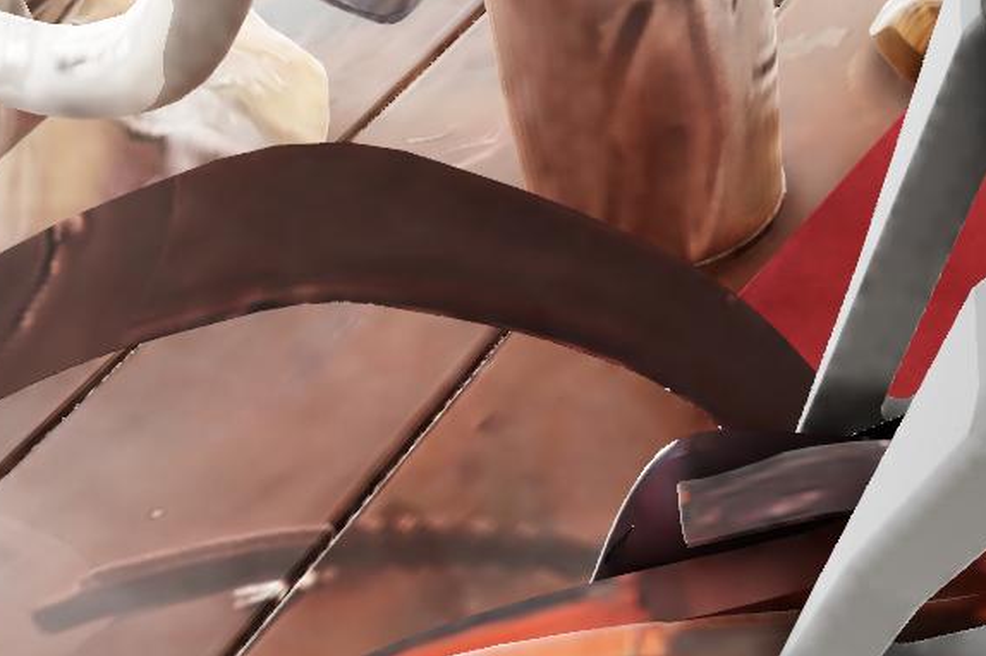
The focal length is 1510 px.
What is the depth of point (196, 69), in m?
0.315
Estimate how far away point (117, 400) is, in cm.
44.6
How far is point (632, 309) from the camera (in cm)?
32.7
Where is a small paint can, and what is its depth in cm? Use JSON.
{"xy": [602, 129], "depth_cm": 40.7}
